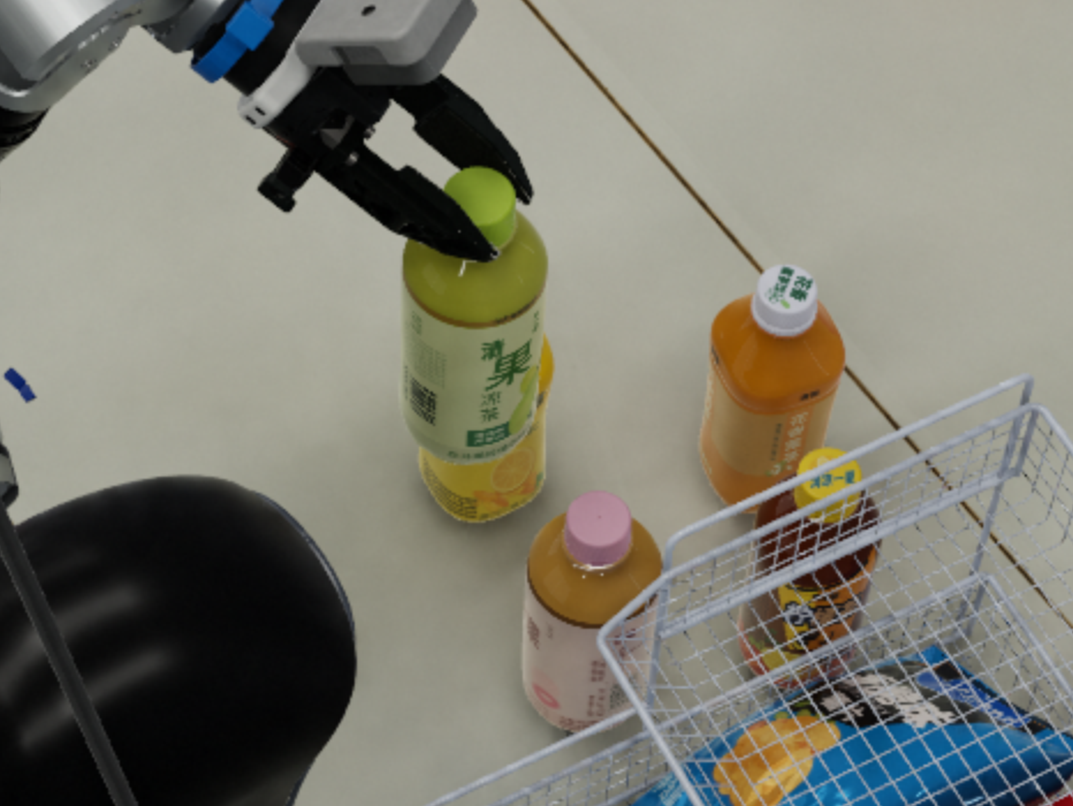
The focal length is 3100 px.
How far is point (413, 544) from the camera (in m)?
1.540
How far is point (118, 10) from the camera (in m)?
1.129
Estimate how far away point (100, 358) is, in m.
1.598
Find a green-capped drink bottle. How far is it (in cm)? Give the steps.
Pixel: (454, 318)
Edges: (400, 335), (543, 338)
Size in the image = √((543 - 400)² + (338 - 335)²) = 143 px
Real size ≈ 5.8 cm
Distance = focal length · real size / size in the image = 3100 · 5.8 / 143 = 125.7 cm
